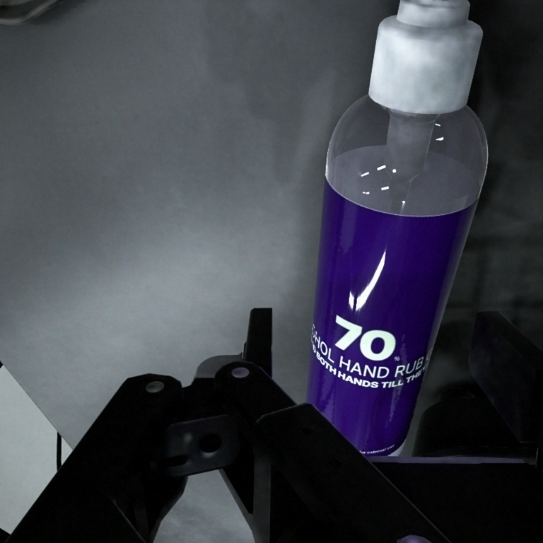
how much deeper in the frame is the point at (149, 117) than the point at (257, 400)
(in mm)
Estimated 84mm.
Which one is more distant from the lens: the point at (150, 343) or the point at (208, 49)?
The point at (150, 343), it's more distant.
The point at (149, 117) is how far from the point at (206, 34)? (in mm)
The distance is about 39mm.
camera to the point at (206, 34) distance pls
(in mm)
Depth: 166mm.
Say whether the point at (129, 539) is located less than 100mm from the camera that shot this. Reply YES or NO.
YES
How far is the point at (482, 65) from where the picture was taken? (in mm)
157mm or so.
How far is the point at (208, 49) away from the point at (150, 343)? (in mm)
That's roughly 154mm.
